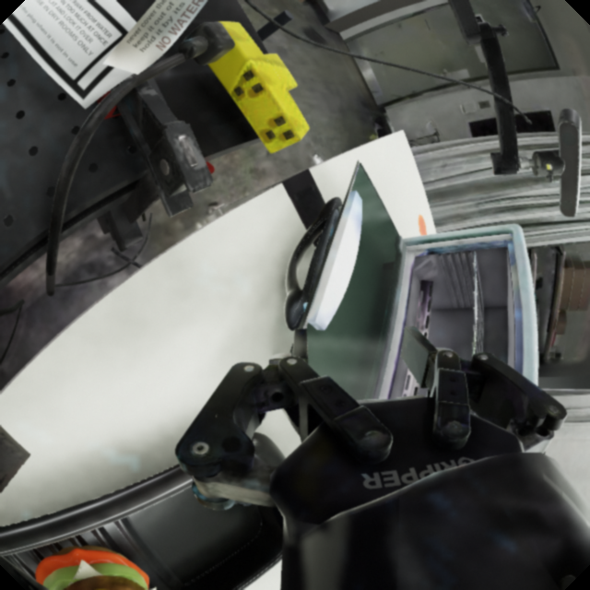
The depth of the surface at <239, 265> exceeds that of the surface at <265, 456> by 4 centimeters.
The range from the camera to the surface at <87, 232> is 68 centimeters.
The surface at <298, 339> sits 15 centimeters from the camera.
From the lens, the surface at <491, 324> is about 36 centimeters away.
The surface at <197, 76> is at a depth of 16 centimeters.
Measured from the camera, the surface at <202, 70> is 16 centimeters away.
The vector from the surface at <87, 232> to the surface at <298, 339> has a length of 87 centimeters.
